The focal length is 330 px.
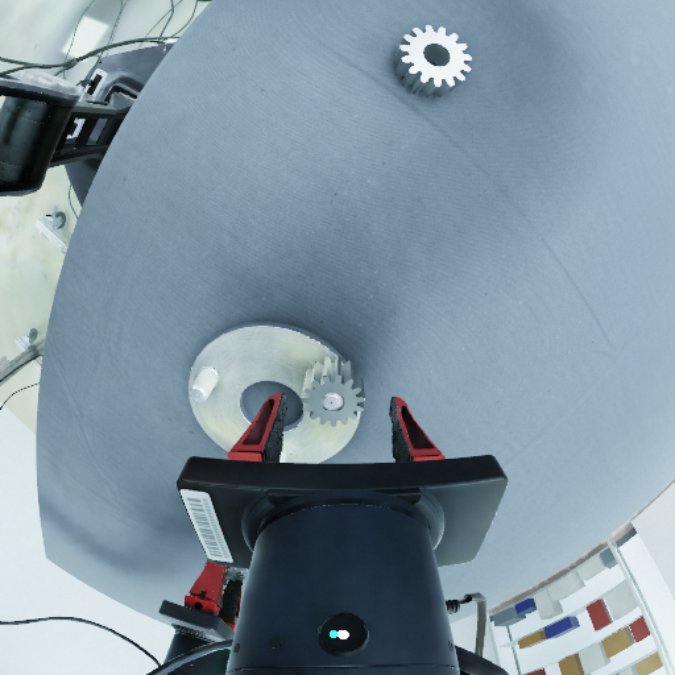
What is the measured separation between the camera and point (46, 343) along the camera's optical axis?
0.236 m

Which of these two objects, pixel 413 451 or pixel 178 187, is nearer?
pixel 413 451

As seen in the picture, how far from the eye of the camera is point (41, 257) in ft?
3.479

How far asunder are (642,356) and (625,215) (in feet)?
0.499

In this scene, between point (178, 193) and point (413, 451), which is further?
point (178, 193)

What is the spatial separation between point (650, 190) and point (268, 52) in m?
0.313

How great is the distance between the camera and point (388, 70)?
155 millimetres

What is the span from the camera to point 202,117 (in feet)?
0.546

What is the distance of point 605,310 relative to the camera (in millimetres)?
218

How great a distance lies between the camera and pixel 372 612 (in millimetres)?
51

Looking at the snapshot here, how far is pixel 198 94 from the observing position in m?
0.159

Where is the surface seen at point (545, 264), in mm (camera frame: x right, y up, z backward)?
(151, 53, -205)

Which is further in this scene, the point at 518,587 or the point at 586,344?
the point at 518,587

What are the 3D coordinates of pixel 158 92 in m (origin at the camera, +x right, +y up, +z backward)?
(-0.119, 0.163, -0.156)

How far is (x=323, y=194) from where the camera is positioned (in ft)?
0.623

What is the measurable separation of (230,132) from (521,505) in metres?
0.466

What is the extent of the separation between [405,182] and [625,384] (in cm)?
30.2
